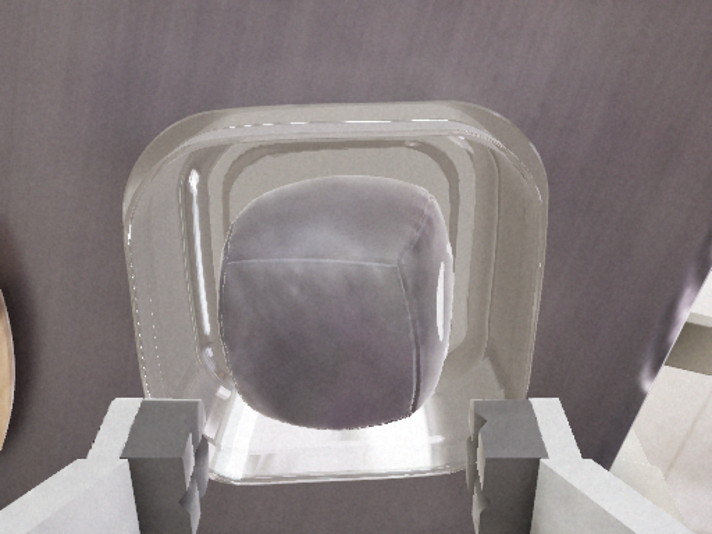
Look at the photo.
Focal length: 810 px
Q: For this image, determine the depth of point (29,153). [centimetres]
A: 18.4 cm
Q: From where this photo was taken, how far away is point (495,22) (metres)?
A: 0.170 m
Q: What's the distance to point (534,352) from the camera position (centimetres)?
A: 20.9 cm
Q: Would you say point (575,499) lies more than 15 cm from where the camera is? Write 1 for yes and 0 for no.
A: 0
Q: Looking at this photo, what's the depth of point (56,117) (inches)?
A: 7.1 in
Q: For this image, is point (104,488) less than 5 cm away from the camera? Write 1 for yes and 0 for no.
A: 0
